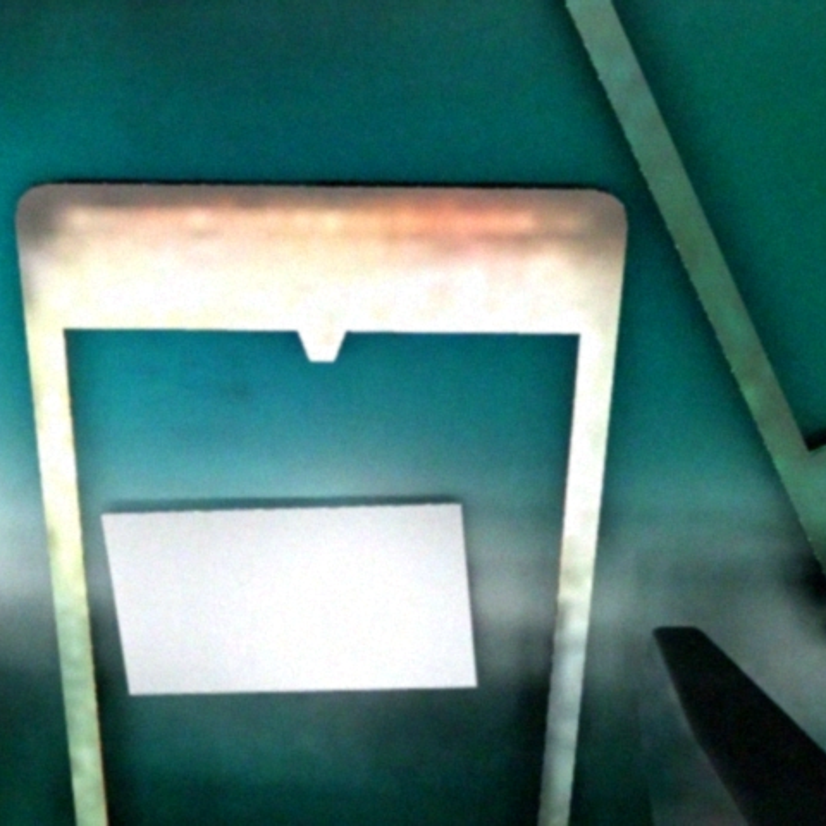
what depth is the flat rectangular sheet at
No need to be exact.

I'd estimate 14 centimeters.

What is the maximum extent of the flat rectangular sheet? No need to be exact.

About 3 centimeters.

